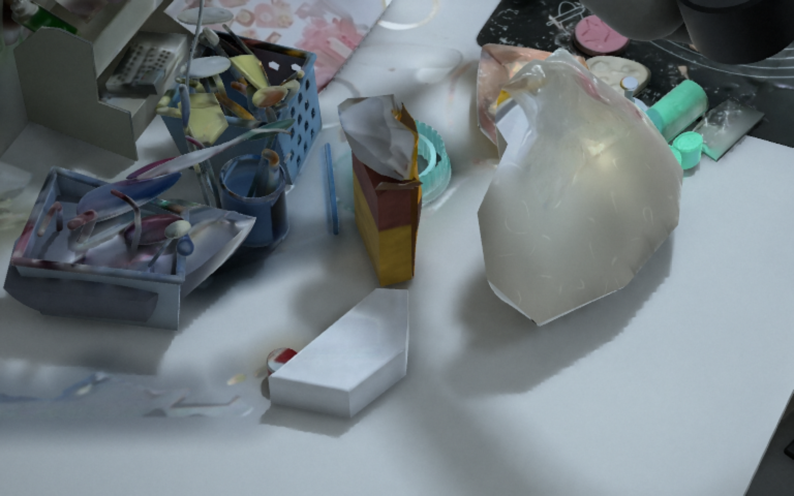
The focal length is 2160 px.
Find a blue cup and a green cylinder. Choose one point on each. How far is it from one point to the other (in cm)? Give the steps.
Blue cup: pixel (252, 183), depth: about 193.7 cm
Green cylinder: pixel (671, 113), depth: about 201.9 cm
Offset in the image plane: about 39.1 cm
Depth offset = 201.9 - 193.7 = 8.2 cm
Straight-line distance = sqrt(offset in the image plane^2 + depth offset^2) = sqrt(39.1^2 + 8.2^2) = 40.0 cm
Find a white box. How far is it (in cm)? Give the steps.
Pixel: (361, 350)
Opposite edges: (298, 408), (408, 317)
Size in pixels = sqrt((408 - 298)^2 + (408 - 317)^2) = 143 px
True size: about 12.3 cm
Distance from the camera = focal length * true size / size in pixels = 2160 * 12.3 / 143 = 185.8 cm
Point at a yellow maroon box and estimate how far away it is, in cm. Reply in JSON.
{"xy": [375, 151], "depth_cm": 182.5}
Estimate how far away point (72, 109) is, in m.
2.03
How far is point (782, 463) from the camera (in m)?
2.47
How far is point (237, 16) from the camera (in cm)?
210.5
